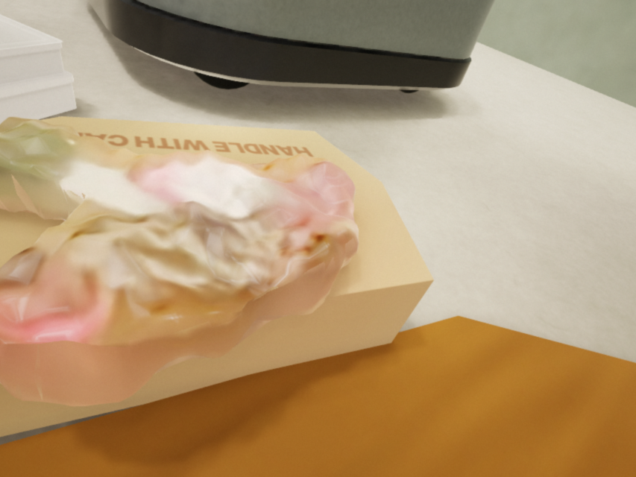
**For the log: distance between point <152, 288> and point <28, 387>?
a. 66 millimeters b. 164 millimeters c. 42 millimeters d. 104 millimeters**
c

**Of point <308, 11> and point <28, 387>, which lies nearer to the camera?
a. point <28, 387> b. point <308, 11>**
a

**which is nearer, point <104, 366> or point <596, 388>
a. point <596, 388> b. point <104, 366>**
b

**From where this photo was taken, how far away is point <281, 82>?
a. 1384 millimeters b. 415 millimeters c. 758 millimeters**
b

**How far from the camera would you say point <237, 469> is?
a. 150 millimeters b. 278 millimeters**
a

**I'd like to know the distance between point <281, 82> and point <237, 469>.
a. 387 millimeters b. 110 millimeters c. 254 millimeters d. 167 millimeters**
a

